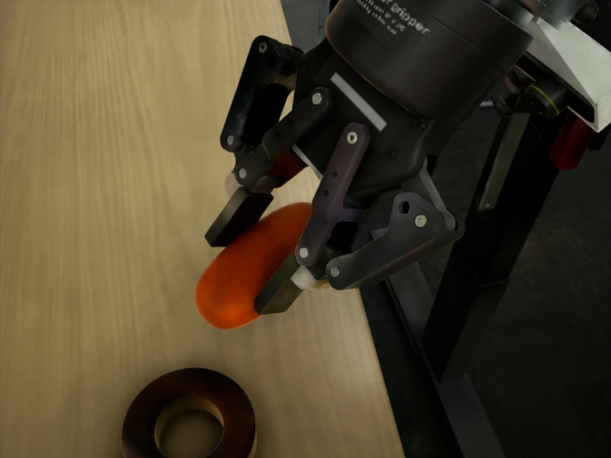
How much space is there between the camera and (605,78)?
0.301m

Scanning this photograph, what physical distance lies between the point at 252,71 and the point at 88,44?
0.275 m

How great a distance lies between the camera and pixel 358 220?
0.315 meters

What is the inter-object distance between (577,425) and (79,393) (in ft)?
3.354

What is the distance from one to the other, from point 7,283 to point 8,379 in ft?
0.212

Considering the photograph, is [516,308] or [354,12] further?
[516,308]

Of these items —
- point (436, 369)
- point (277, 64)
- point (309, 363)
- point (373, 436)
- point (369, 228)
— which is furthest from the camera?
point (369, 228)

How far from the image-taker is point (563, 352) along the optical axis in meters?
1.248

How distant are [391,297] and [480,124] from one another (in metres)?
0.552

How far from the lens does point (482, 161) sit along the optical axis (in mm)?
1542

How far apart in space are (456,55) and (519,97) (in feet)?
1.034

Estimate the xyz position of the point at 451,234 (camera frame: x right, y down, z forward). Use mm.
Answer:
(60, 2, 279)

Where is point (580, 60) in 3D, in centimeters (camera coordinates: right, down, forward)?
(12.3, -7.6, 30.3)

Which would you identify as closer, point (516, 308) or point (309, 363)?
point (309, 363)

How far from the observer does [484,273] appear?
89.9cm

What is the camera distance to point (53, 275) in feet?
1.347

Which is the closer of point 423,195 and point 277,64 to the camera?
point 423,195

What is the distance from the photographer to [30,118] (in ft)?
1.620

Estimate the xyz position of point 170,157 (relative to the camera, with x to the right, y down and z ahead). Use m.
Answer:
(-0.094, -0.050, 0.474)

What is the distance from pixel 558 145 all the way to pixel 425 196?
0.400m

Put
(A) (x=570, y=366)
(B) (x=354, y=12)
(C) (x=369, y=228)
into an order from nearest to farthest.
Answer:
1. (B) (x=354, y=12)
2. (A) (x=570, y=366)
3. (C) (x=369, y=228)

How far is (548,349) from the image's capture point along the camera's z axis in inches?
49.27

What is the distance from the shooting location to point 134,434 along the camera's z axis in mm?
332
